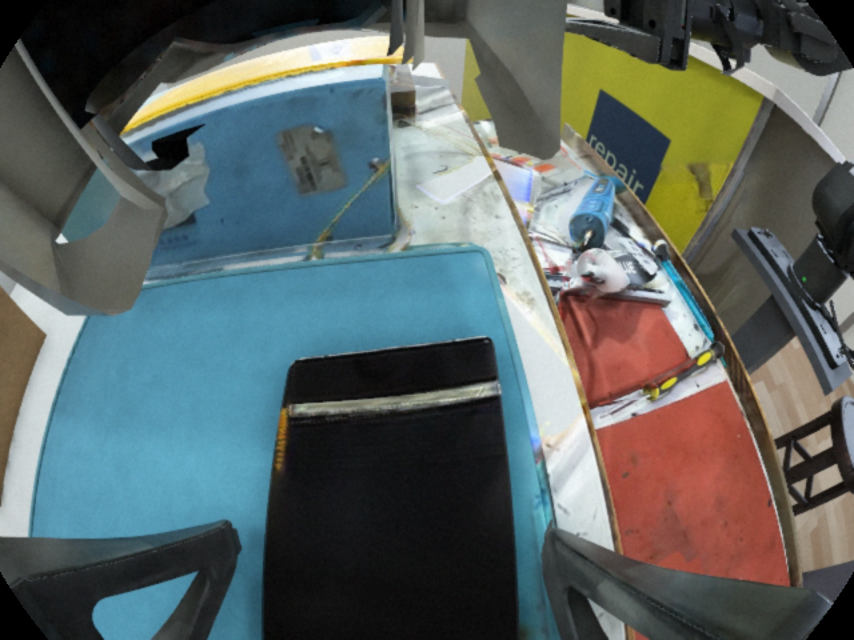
Robot, how far forward along the gripper's pointing direction is the yellow packaging bag at (350, 55) from your fingertips?
60 millimeters.

Horizontal and vertical move so the jaws point at the yellow packaging bag at (350, 55)?
Left by 25 millimeters, up by 192 millimeters.

Test item: indicate whether the thin blue screwdriver at (662, 248) is located left or right of the gripper.
Right.

how far is pixel (449, 516) off the gripper centerline, left or right?
Right by 19 millimeters.

Pixel (259, 84) sideways from the fingers: how far?
Left by 67 millimeters.

From the wrist cam's point of view, where is pixel (235, 216) relative to the gripper's aim, horizontally and vertically?
Left by 84 millimeters, up by 114 millimeters.

vertical offset of pixel (259, 84) from the tool axis in the end effector's frame?
Up by 175 millimeters.

